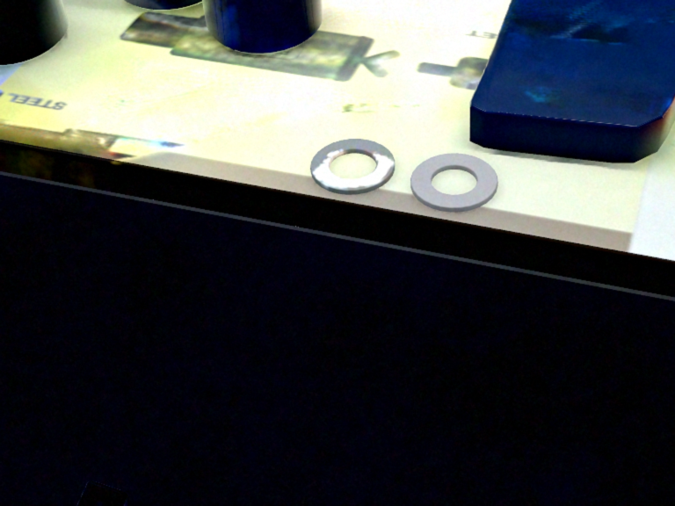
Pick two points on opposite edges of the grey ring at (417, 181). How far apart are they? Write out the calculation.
Physical span ≈ 5.8 cm
Edge pixels: (410, 182), (498, 182)
Span in pixels = 498 - 410 = 88 px
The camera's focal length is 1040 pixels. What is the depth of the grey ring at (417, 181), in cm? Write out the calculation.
Distance = focal length × physical span / span in pixels = 1040 × 5.8 / 88 = 68.5 cm
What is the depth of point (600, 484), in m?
1.408
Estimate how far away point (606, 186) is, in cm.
69.3
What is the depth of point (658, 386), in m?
1.531
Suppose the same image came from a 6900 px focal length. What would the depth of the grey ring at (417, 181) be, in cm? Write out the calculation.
Distance = focal length × physical span / span in pixels = 6900 × 5.8 / 88 = 454.8 cm
